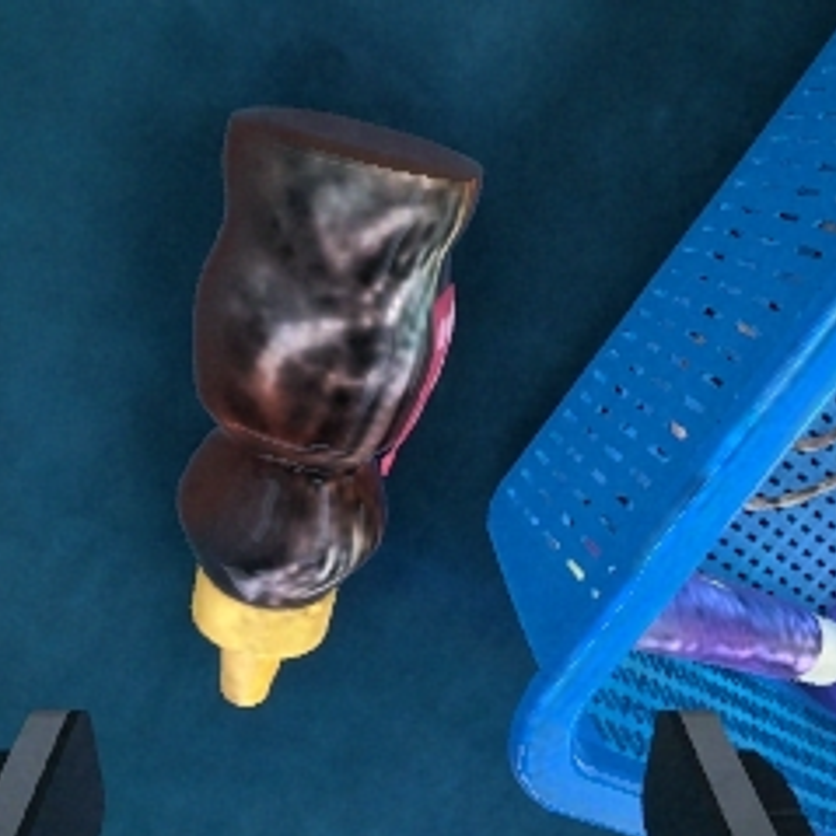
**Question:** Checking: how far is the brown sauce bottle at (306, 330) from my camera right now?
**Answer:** It's about 20.0 cm away.

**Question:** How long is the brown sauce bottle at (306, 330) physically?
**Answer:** My estimate is 11.4 cm.

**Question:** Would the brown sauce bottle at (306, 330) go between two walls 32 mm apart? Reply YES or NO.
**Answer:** NO

